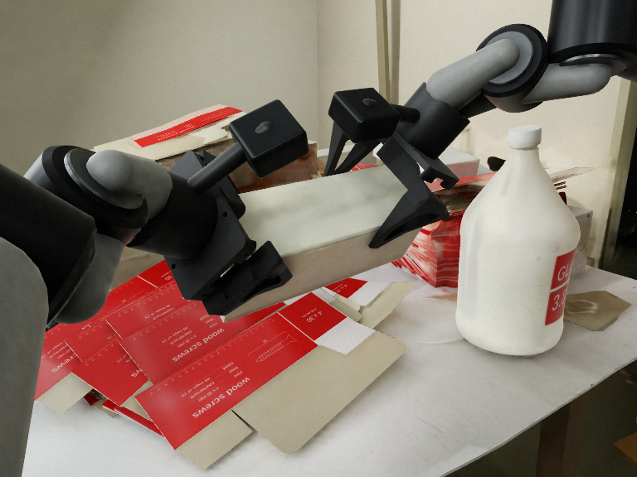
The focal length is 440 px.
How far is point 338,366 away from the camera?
0.602 m

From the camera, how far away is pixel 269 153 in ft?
0.947

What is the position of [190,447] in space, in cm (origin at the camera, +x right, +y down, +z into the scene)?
(-14.6, 23.8, 50.3)

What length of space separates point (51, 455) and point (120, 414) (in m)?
0.083

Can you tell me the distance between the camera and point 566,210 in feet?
1.861

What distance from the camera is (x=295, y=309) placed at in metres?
0.707

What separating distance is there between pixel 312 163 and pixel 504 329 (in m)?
0.669

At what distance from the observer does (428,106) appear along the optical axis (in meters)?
0.384

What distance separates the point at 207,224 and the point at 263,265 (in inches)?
1.96

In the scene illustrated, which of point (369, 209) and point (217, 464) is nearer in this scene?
point (369, 209)

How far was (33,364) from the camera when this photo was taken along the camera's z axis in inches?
4.59

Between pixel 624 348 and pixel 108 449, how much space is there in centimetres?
69.2

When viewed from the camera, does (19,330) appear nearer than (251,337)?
Yes

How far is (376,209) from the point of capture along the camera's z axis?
434 millimetres

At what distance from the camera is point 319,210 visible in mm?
411

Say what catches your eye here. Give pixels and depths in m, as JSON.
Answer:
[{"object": "cardboard scrap", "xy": [580, 305], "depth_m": 0.730}, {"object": "flat red carton", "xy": [304, 346], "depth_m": 0.643}, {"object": "flattened carton", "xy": [184, 122], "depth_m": 1.022}, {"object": "white plastic jug", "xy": [528, 225], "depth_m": 0.540}]

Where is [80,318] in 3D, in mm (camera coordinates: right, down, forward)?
(-101, 34, 187)

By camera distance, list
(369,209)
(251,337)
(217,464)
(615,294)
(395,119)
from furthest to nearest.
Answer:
(615,294)
(251,337)
(217,464)
(369,209)
(395,119)
